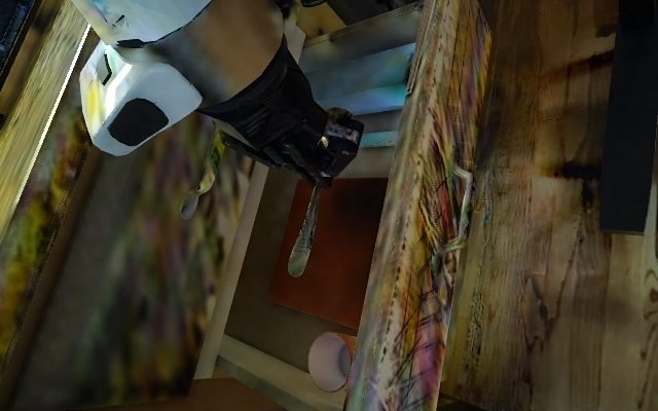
Measured from the camera, the closer of the steel spoon at (301, 249) and the spot at (602, 184) is the steel spoon at (301, 249).
In terms of distance to the camera, between the spot at (504, 10) and the spot at (39, 45) the larger belongs to the spot at (504, 10).
The spot at (95, 217) and the spot at (2, 311) differ in depth, and the closer of them is the spot at (2, 311).
Looking at the spot at (561, 46) and the spot at (142, 105), what sits nearer the lens is the spot at (142, 105).
